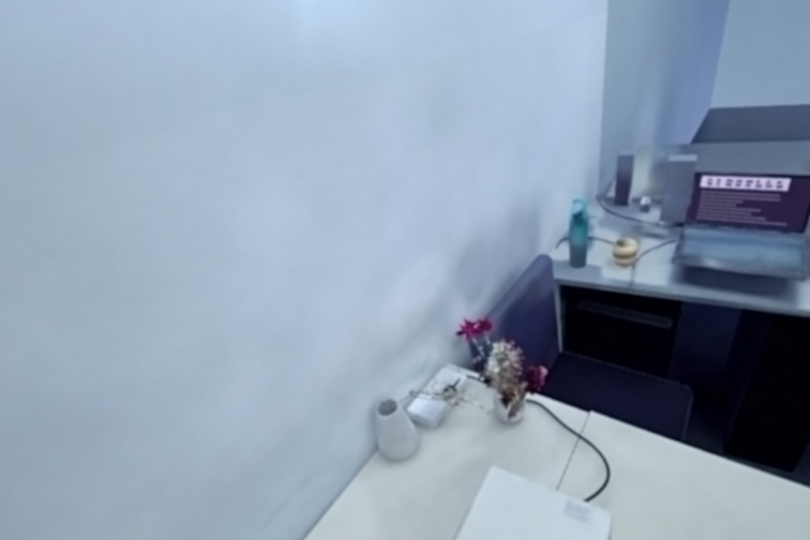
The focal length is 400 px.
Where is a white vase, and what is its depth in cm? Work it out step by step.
Pixel: (405, 446)
Opposite edges: (379, 402), (407, 459)
Apparent size = √((407 - 379)² + (459 - 402)²) = 64 px
Real size ≈ 13.8 cm
Depth = focal length · real size / apparent size = 400 · 13.8 / 64 = 86.2 cm
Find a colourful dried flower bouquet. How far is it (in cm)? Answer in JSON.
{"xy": [531, 379], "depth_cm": 69.7}
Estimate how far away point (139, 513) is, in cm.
52.0
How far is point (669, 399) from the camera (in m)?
1.261
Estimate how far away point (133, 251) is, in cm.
45.7
